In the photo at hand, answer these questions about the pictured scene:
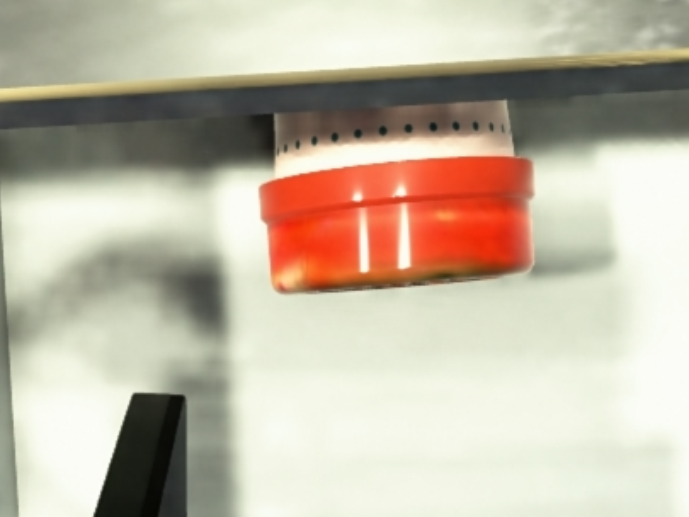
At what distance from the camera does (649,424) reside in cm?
38.9

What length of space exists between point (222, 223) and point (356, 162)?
0.080 m

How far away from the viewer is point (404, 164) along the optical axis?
0.315 meters

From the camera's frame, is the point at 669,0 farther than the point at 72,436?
No

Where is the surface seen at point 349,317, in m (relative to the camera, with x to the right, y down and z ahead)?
(0.002, 0.018, 0.389)

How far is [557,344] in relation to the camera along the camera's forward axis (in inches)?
15.34

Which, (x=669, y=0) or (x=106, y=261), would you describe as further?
(x=106, y=261)

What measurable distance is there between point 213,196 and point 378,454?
94 millimetres

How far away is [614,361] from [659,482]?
0.039 m

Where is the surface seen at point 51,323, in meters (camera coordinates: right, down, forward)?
(-0.090, 0.020, 0.389)

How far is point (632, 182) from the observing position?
390mm

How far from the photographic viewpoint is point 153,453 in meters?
0.135

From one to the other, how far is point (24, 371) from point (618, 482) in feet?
0.609

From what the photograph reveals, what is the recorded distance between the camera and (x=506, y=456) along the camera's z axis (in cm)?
38.9

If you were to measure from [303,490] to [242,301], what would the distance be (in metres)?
0.061

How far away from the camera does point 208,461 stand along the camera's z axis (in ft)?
1.276

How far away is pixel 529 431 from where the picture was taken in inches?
15.33

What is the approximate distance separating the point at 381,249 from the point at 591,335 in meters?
0.102

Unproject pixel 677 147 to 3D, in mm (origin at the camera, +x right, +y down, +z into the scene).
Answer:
(102, -34, 390)

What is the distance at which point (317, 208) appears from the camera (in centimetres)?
32.2
